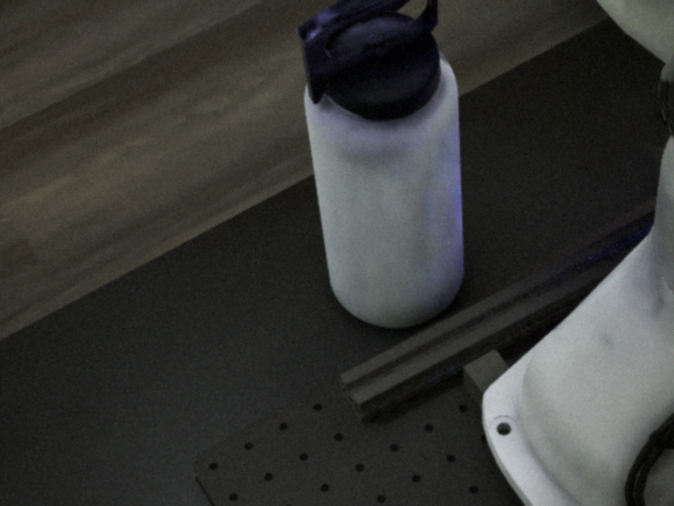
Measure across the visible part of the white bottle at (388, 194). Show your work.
Real span ~ 8.7 cm
Endpoints: (319, 204), (460, 184)
Apparent span = sqrt((460 - 319)**2 + (204 - 184)**2) = 142 px
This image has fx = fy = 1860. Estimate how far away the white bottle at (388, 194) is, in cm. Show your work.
Distance from the camera = focal length * real span / apparent span = 1860 * 8.7 / 142 = 114.0 cm
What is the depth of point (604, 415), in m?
1.044
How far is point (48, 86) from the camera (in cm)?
233.7
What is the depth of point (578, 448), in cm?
105.5
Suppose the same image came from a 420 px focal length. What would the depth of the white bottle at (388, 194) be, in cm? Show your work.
Distance from the camera = focal length * real span / apparent span = 420 * 8.7 / 142 = 25.7 cm
